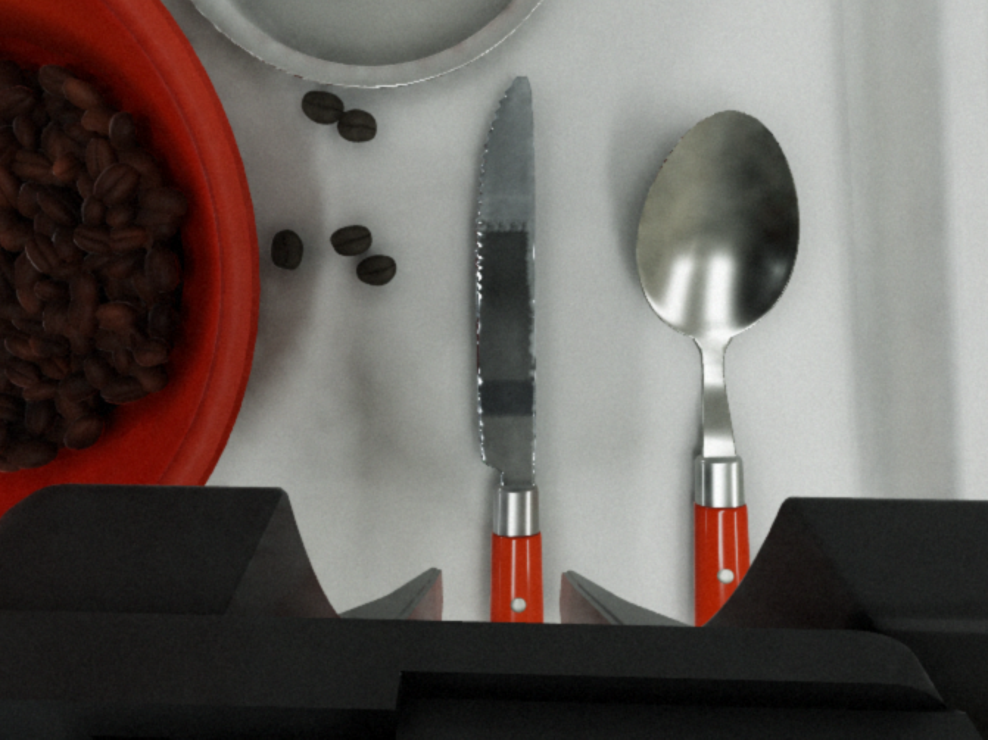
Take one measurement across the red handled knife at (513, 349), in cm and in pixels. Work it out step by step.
Actual span ≈ 1.6 cm
Endpoints: (477, 350), (535, 349)
Span in pixels = √((535 − 477)² + (350 − 349)²) = 58 px
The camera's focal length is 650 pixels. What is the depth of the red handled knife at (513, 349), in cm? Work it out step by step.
Distance from the camera = focal length × actual span ÷ span in pixels = 650 × 1.6 ÷ 58 = 17.9 cm
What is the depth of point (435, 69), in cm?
14.8
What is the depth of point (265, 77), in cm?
17.4
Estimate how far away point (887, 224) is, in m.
0.173
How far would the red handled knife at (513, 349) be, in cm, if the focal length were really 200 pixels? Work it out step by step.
Distance from the camera = focal length × actual span ÷ span in pixels = 200 × 1.6 ÷ 58 = 5.5 cm
